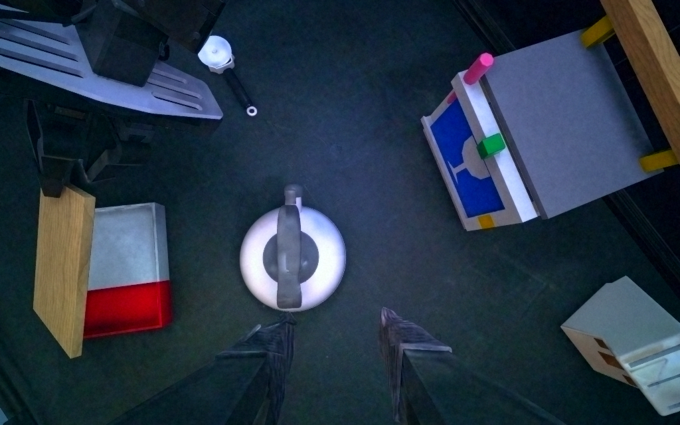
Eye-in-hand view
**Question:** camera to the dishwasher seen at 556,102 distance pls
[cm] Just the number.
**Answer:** 30.6

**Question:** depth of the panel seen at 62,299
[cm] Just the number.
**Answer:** 25.8

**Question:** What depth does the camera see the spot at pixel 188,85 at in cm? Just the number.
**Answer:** 26.0

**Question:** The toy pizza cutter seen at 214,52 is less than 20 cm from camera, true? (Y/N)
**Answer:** N.

